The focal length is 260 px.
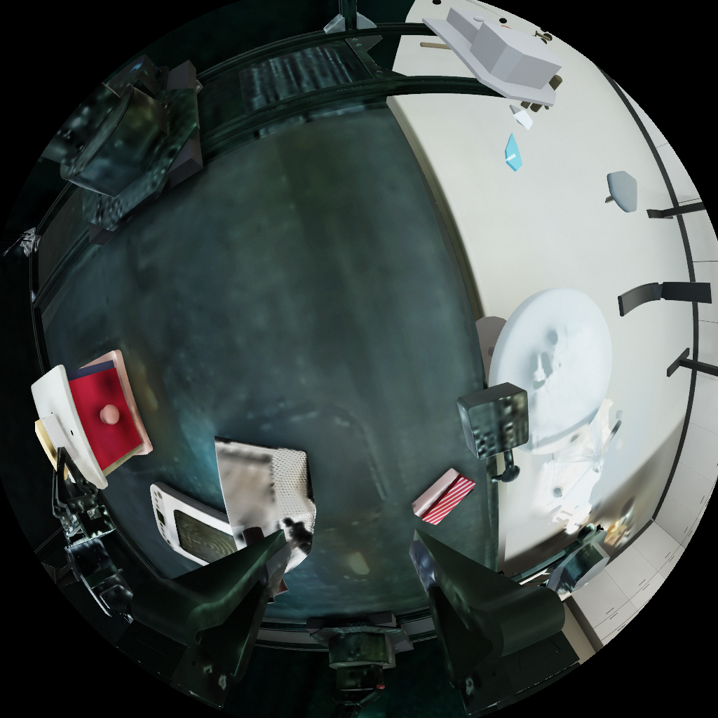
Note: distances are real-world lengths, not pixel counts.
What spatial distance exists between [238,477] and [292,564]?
0.310ft

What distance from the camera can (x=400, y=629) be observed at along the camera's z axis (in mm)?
317

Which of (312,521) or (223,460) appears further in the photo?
(223,460)

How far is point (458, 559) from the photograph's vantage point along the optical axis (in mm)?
68

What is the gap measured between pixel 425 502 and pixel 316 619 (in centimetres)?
41.9

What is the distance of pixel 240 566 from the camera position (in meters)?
0.064

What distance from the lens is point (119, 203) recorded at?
16.9 cm

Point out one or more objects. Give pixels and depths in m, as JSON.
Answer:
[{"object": "striped block", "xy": [438, 503], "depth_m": 0.257}]

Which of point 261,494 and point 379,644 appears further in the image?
point 379,644

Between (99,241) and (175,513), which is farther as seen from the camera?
(175,513)

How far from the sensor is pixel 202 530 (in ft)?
0.868

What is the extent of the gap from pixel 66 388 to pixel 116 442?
97 millimetres

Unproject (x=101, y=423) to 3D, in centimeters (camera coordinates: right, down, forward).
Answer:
(-31.3, 7.9, 19.8)

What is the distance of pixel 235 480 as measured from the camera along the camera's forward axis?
0.200m

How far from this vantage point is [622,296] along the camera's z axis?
20.40 inches

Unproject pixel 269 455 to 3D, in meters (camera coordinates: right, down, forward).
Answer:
(-0.094, 0.102, 0.251)

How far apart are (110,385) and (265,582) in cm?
33.1

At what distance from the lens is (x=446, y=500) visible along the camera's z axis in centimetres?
25.6
